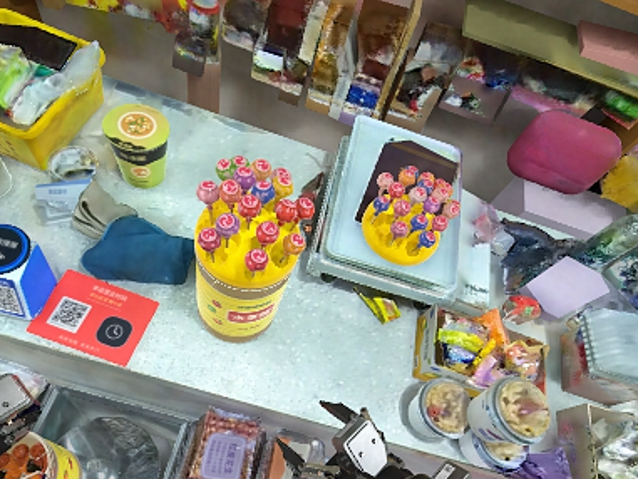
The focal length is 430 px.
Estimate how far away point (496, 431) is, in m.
0.599
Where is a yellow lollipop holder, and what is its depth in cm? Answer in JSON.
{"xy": [409, 233], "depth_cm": 68.9}
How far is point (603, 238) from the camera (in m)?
0.875
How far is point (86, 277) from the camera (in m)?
0.716
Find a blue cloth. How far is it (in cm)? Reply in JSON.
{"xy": [138, 263], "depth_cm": 72.9}
